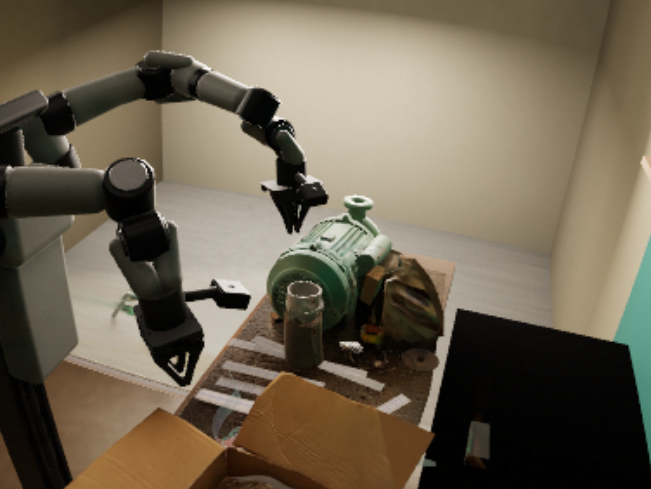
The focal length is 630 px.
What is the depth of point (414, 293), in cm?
148.0
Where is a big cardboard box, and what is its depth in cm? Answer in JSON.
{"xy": [137, 475], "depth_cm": 88.6}
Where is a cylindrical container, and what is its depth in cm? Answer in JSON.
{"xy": [309, 316], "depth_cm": 127.0}
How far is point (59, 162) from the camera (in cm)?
105.5
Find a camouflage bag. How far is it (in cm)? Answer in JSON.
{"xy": [406, 307], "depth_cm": 145.2}
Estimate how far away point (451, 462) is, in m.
1.434
